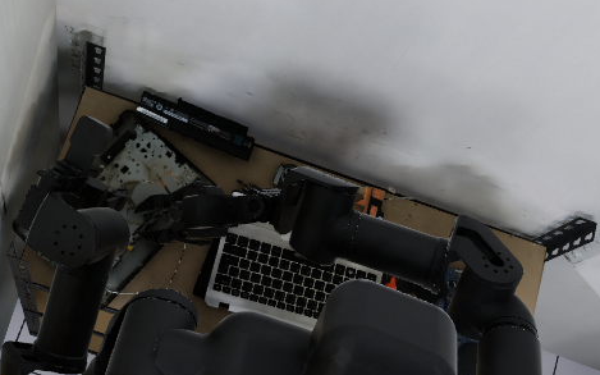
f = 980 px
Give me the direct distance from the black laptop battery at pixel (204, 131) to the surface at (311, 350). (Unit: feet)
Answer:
2.4 feet
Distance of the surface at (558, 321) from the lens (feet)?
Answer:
7.3 feet
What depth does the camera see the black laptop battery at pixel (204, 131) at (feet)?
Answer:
5.5 feet
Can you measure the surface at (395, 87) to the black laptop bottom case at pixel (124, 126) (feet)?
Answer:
1.6 feet
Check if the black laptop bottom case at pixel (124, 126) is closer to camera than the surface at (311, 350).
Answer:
No
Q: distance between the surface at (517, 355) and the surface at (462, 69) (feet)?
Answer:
1.3 feet
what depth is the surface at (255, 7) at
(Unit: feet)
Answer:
4.4 feet
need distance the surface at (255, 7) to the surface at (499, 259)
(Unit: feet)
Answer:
1.6 feet
